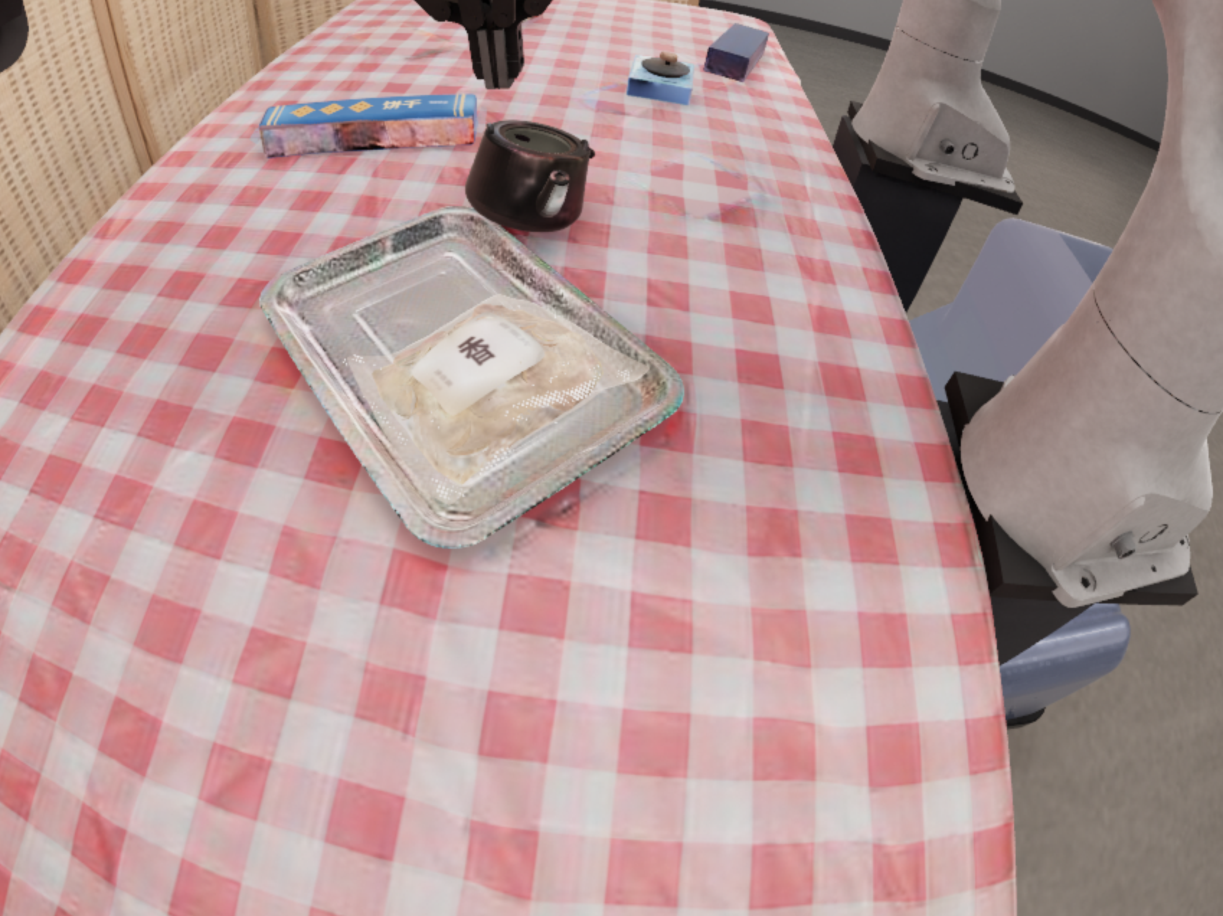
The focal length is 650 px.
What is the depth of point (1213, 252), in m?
0.18
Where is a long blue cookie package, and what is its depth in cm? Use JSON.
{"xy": [352, 130], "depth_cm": 57.2}
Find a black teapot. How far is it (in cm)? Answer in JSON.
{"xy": [535, 157], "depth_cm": 44.8}
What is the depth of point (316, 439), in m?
0.36
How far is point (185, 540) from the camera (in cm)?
30.5
